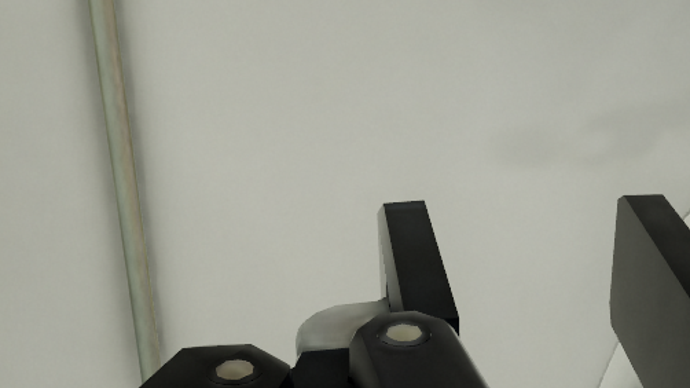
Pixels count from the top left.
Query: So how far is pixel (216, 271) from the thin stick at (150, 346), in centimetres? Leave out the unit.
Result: 2.1
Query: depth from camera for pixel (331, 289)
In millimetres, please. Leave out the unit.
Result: 265
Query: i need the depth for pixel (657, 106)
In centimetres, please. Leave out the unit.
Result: 26.2
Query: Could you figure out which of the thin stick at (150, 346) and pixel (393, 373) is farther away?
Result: thin stick at (150, 346)
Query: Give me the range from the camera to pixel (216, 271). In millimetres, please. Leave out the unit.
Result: 258
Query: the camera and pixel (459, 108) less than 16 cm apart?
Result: no
